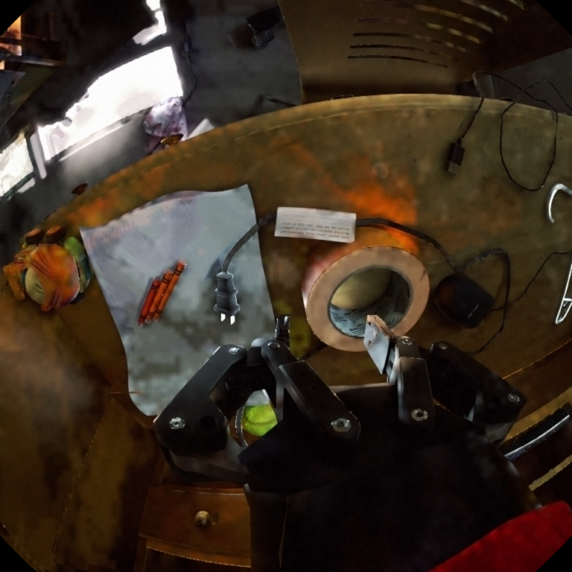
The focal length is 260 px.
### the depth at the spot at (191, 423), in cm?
From the lens, the spot at (191, 423) is about 6.8 cm away.

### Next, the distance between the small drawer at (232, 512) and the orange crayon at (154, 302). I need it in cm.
The straight-line distance between the small drawer at (232, 512) and the orange crayon at (154, 302) is 26.3 cm.

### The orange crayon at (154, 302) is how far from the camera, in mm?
From the viewpoint of this photo, the orange crayon at (154, 302) is 267 mm away.

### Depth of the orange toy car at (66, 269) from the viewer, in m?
In camera coordinates, the orange toy car at (66, 269) has a depth of 0.211 m.

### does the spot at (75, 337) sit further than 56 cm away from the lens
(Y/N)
N

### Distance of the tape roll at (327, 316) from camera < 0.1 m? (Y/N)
N

